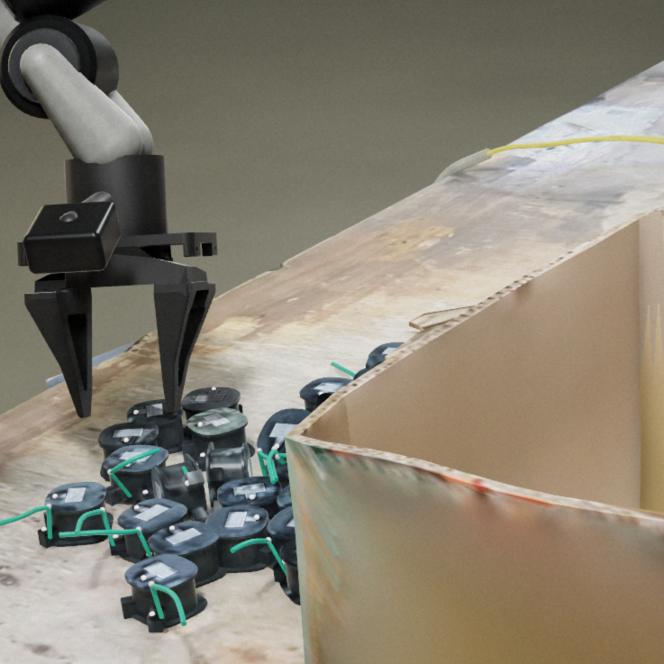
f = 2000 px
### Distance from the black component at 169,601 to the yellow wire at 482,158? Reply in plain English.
The actual distance between the yellow wire at 482,158 and the black component at 169,601 is close to 70.7 cm.

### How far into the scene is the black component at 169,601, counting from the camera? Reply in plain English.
The depth at the black component at 169,601 is 97.2 cm.

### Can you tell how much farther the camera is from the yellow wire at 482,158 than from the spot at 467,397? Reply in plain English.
The depth of the yellow wire at 482,158 minus the depth of the spot at 467,397 comes out to 71.1 cm.

